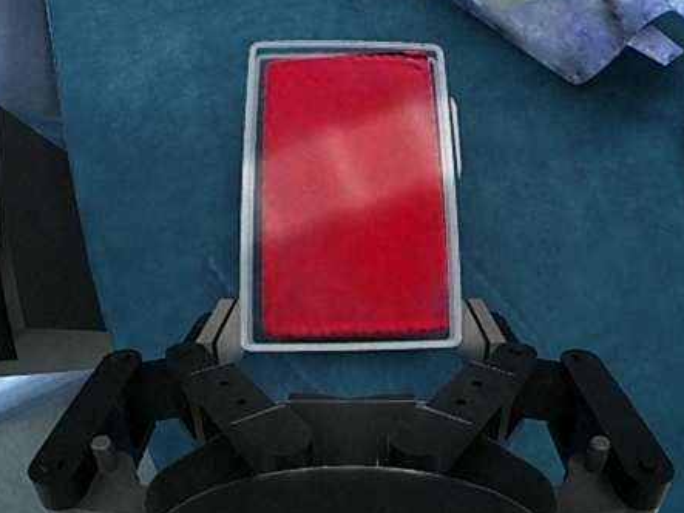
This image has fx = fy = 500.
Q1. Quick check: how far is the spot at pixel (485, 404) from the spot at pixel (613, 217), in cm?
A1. The distance from the spot at pixel (485, 404) to the spot at pixel (613, 217) is 16.9cm.

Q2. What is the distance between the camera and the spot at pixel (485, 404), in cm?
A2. Seen from the camera, the spot at pixel (485, 404) lies at a depth of 10.3cm.

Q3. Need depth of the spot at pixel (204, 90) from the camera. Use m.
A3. The range from the camera to the spot at pixel (204, 90) is 0.240m.

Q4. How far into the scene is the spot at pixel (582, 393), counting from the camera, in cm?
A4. From where the picture was taken, the spot at pixel (582, 393) is about 11.3cm away.

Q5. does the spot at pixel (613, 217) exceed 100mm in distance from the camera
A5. yes

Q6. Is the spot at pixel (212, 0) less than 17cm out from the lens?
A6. no

